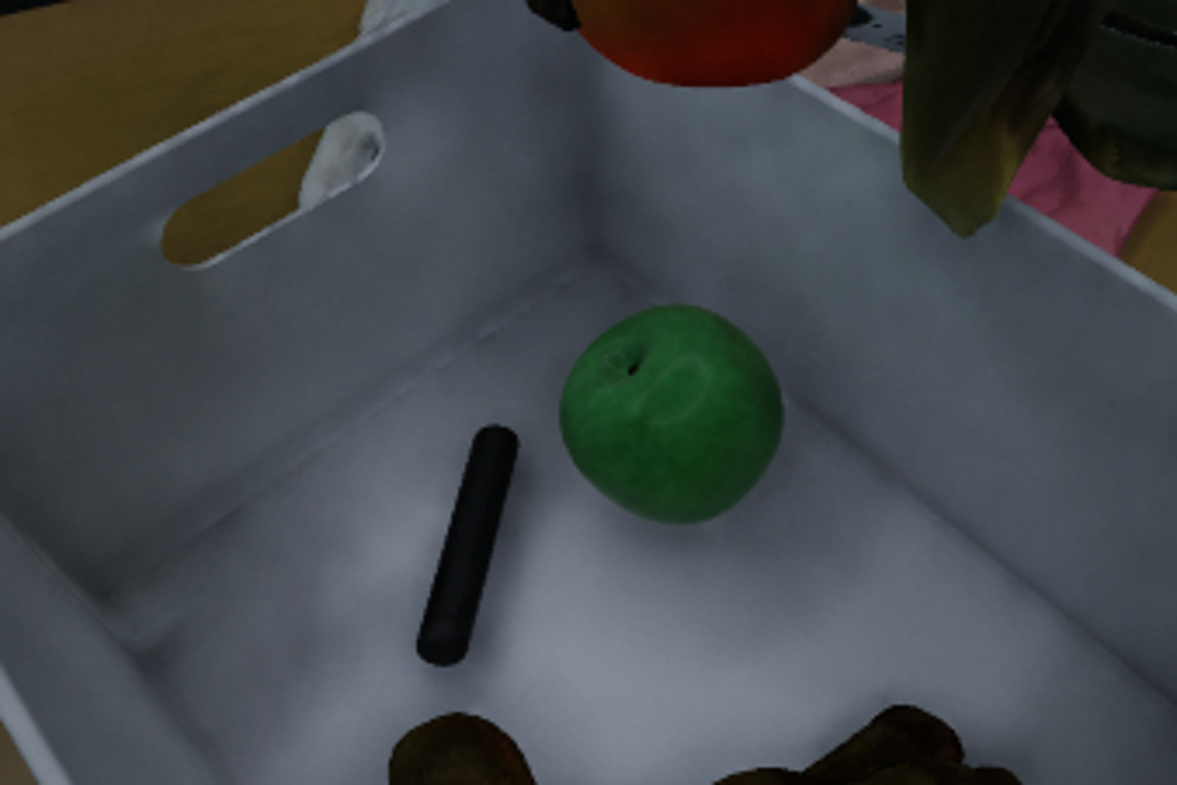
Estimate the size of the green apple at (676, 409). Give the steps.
Actual size ≈ 7.5 cm
Endpoints: (597, 489), (749, 337)
Size in pixels = √((749 − 597)² + (489 − 337)²) = 215 px
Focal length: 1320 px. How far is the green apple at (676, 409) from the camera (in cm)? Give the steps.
Distance = focal length × actual size ÷ size in pixels = 1320 × 7.5 ÷ 215 = 46.0 cm
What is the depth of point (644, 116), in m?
0.506
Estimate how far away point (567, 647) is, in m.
0.466
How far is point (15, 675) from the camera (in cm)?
30.3
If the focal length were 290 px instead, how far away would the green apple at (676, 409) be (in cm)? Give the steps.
Distance = focal length × actual size ÷ size in pixels = 290 × 7.5 ÷ 215 = 10.1 cm
